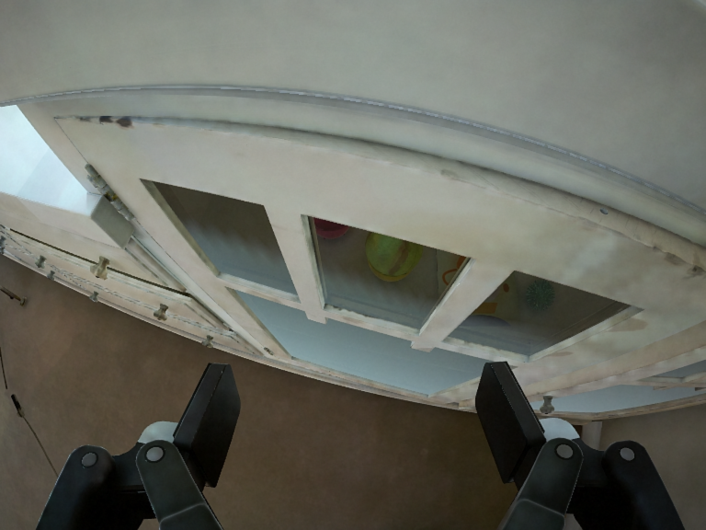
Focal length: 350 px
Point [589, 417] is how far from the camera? 86.2 centimetres
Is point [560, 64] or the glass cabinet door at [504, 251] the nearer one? Point [560, 64]
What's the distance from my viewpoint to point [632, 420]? 72.2 centimetres
